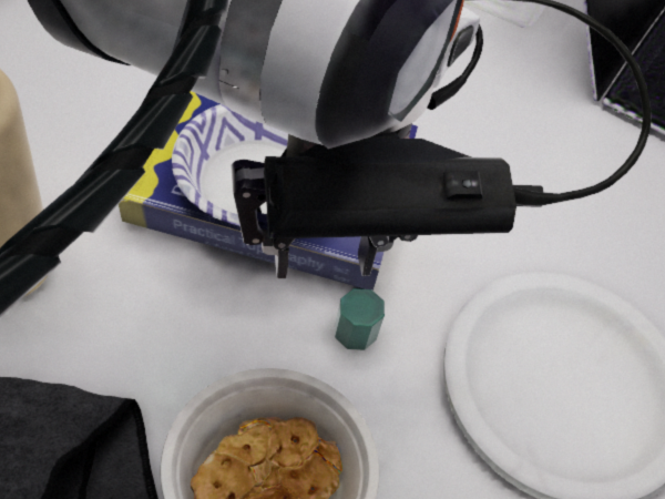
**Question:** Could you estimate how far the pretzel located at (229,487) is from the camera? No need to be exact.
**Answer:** Estimated at 61 cm.

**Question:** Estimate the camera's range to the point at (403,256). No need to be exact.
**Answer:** About 80 cm.

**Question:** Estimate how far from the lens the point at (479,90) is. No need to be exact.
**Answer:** It's 96 cm away.

